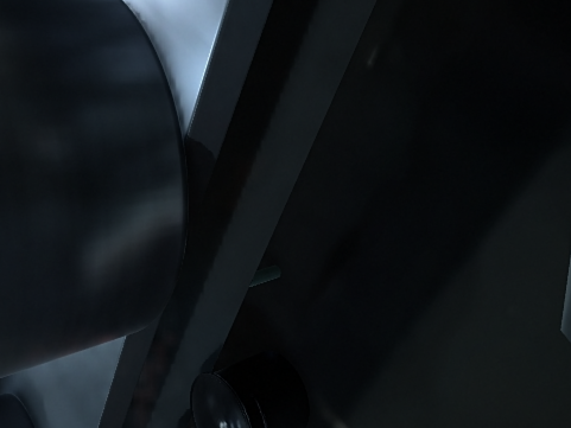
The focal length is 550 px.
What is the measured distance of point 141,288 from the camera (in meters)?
0.455

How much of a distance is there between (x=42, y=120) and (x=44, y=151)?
21 mm

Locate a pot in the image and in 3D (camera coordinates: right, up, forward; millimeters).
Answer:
(276, 404), at (-26, -519, 1514)

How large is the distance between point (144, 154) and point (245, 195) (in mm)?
779

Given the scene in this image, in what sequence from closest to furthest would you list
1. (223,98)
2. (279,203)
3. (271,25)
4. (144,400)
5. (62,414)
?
(223,98) → (62,414) → (271,25) → (279,203) → (144,400)

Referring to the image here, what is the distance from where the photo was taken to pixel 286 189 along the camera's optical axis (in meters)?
1.280

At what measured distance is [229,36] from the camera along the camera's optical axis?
0.398m

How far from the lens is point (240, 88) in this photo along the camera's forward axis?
437mm

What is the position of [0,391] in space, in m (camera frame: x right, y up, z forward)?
(-0.536, -0.335, 1.055)

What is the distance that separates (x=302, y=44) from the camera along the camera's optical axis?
0.991 m

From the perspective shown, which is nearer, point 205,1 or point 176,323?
point 205,1

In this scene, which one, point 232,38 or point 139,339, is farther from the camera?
point 139,339

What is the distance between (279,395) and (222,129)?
3.988 feet

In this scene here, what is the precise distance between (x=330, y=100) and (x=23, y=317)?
2.853 ft

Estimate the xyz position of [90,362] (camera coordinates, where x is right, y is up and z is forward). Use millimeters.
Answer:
(-238, -181, 683)

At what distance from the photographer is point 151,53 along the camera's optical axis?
439mm

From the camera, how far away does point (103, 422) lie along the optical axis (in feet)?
2.303

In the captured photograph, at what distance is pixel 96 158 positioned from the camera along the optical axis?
391mm
